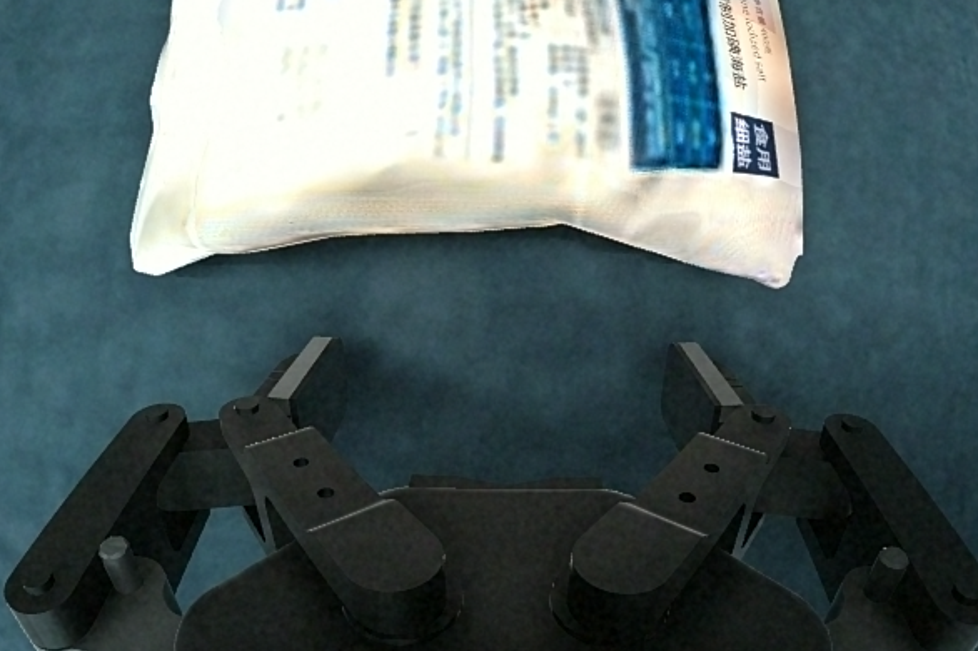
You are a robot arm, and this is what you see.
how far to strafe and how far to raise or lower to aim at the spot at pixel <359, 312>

Approximately 1.6 in to the left and 0.5 in up.

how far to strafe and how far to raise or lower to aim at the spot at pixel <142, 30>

Approximately 4.9 in to the left and 4.1 in up.

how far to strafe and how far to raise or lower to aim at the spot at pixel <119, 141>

Approximately 5.0 in to the left and 2.6 in up.

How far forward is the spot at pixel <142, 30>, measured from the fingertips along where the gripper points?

It's 1.4 in.

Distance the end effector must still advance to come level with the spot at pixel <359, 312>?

Approx. 0.3 in.

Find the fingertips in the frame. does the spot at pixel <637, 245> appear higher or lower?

In the frame, the spot at pixel <637, 245> appears higher than the fingertips.

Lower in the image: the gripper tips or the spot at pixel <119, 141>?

The gripper tips are lower in the image.

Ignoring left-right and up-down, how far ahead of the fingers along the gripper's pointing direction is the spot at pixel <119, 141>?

Close to 0.9 in.

